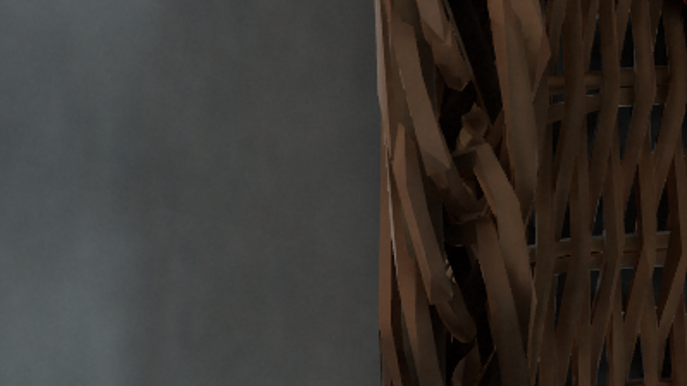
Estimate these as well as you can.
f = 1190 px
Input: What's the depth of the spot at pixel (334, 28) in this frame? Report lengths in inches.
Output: 6.8 inches
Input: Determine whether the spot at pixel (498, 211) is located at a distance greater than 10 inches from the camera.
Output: no
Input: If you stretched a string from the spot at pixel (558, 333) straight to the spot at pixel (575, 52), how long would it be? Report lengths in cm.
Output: 4.1 centimetres
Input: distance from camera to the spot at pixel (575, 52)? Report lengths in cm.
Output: 16.6 centimetres
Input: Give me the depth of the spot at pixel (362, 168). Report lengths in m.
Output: 0.177 metres
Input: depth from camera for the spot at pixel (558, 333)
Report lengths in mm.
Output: 174 millimetres
